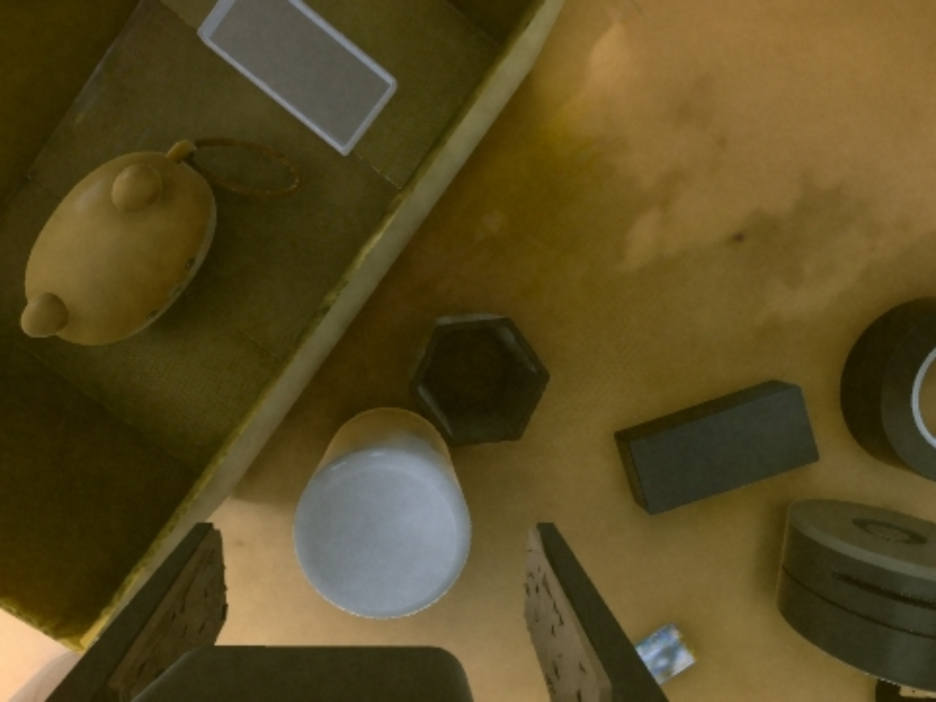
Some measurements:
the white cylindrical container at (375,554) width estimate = 49 mm
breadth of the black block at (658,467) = 33 mm
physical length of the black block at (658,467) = 68 mm
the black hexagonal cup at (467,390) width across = 43 mm
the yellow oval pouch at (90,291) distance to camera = 144 mm
